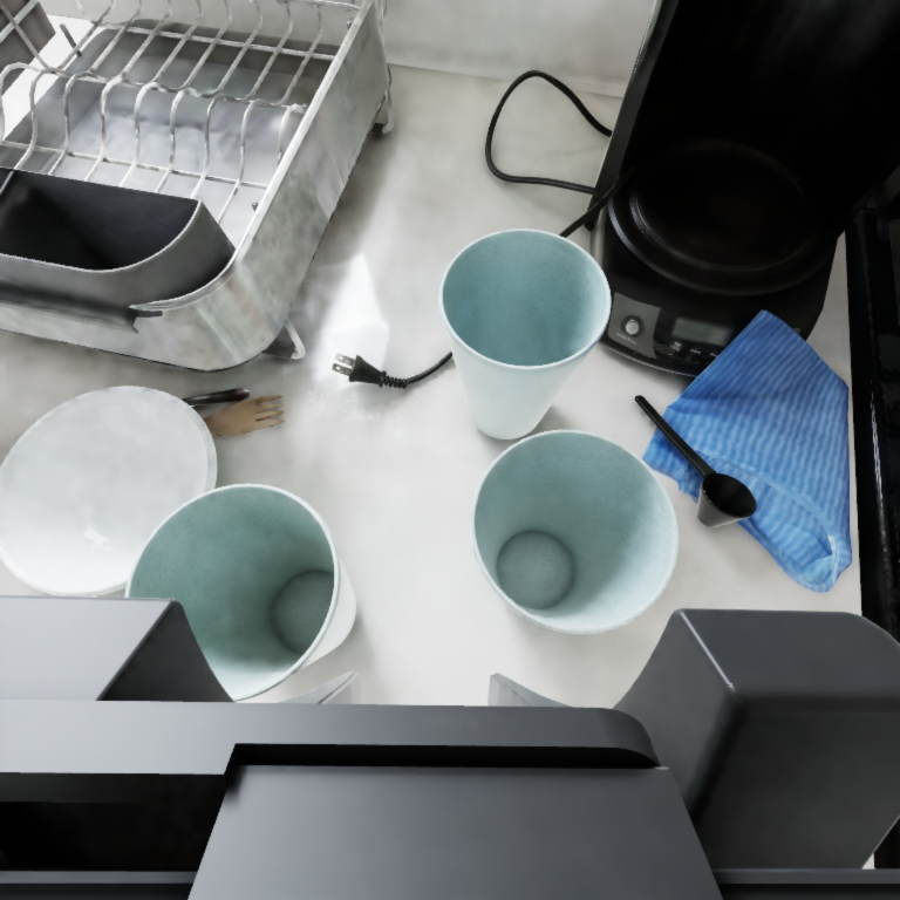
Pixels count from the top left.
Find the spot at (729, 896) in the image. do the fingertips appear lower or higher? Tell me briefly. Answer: The fingertips are higher in the image.
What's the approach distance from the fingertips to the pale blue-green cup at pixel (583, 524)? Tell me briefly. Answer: Looks like 0.151 m.
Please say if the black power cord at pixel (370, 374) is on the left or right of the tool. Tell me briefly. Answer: left
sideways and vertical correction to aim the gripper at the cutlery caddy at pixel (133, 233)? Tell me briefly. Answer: Roughly 0.173 m left and 0.109 m up.
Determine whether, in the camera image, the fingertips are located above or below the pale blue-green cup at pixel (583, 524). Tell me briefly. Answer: In the camera image, the fingertips are below the pale blue-green cup at pixel (583, 524).
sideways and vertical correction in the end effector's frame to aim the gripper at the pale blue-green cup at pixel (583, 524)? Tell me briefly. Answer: You'd move 0.090 m right and 0.048 m down.
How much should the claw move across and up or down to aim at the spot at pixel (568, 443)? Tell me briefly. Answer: That's 0.066 m right and 0.022 m up.
